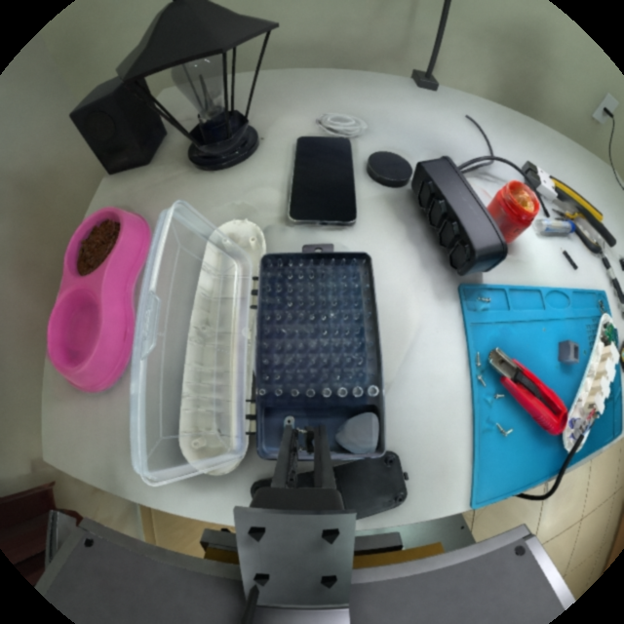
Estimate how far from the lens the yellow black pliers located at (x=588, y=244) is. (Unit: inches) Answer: I'd estimate 10.5 inches.
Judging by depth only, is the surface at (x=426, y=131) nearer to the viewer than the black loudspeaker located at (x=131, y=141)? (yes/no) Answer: No.
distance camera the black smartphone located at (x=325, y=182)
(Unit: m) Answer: Close to 0.277 meters.
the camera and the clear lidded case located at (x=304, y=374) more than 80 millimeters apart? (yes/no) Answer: Yes.
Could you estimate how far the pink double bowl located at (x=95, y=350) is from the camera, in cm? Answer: Around 19.1 centimeters.
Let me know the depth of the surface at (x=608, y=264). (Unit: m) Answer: Roughly 0.254 meters from the viewpoint.
